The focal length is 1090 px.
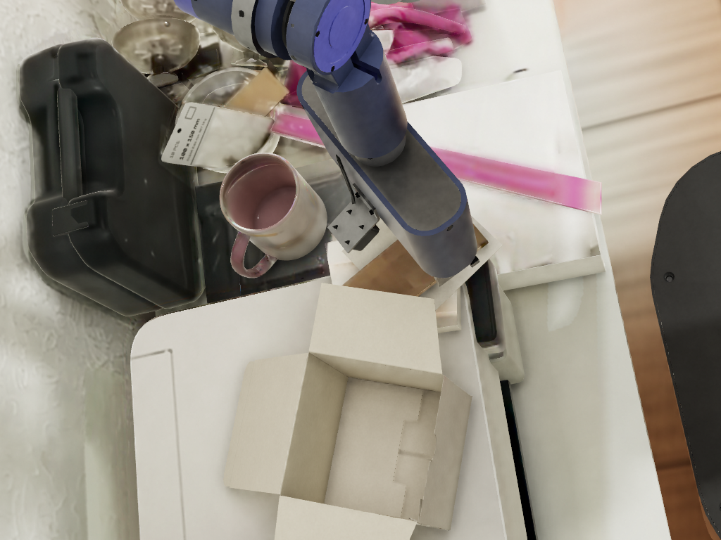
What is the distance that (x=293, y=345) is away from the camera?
95.5 cm

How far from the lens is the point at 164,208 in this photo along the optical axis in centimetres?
113.1

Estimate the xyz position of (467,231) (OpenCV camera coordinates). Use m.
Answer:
(0.072, -0.026, 0.730)

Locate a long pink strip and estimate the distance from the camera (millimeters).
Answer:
[588, 197], 1034 millimeters

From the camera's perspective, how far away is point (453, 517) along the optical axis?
868 millimetres

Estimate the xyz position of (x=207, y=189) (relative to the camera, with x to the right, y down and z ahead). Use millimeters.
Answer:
(-165, -87, 1171)

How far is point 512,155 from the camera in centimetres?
107.4

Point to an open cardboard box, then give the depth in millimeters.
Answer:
[379,395], 913 millimeters

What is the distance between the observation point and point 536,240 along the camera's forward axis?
104.1 cm

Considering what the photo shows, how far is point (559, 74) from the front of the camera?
108.5 cm

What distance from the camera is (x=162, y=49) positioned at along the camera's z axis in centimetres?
120.5

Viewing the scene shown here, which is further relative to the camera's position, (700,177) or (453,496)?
(700,177)

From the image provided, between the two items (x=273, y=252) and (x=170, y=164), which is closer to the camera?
(x=273, y=252)

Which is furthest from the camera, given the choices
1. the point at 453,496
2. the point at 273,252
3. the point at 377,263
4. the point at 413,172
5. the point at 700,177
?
the point at 700,177

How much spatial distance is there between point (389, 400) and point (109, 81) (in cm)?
43.7

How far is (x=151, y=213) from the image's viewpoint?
1.098m

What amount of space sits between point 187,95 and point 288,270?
0.248 m

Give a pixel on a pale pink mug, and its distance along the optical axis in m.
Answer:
(274, 222), 1.126 m

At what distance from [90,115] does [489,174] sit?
0.400m

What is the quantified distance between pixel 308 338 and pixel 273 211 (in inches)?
8.65
